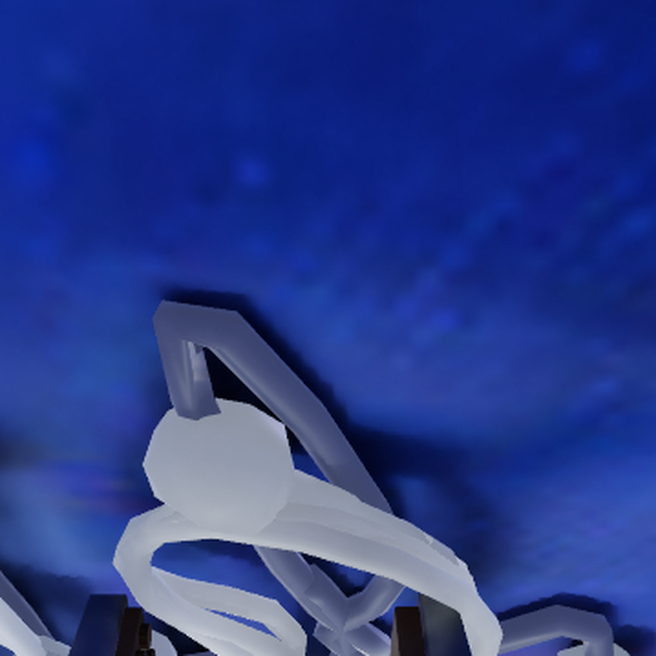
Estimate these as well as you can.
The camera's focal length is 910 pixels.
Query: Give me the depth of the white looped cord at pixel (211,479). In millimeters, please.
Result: About 93 mm.
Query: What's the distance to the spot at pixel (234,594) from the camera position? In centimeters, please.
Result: About 11.9 cm.
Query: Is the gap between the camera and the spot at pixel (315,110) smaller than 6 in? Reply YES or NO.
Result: YES.
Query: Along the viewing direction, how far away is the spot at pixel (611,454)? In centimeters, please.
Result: About 10.7 cm.
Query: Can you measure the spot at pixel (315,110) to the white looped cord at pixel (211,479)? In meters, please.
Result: About 0.039 m.
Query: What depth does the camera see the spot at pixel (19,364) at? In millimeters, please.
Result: About 95 mm.
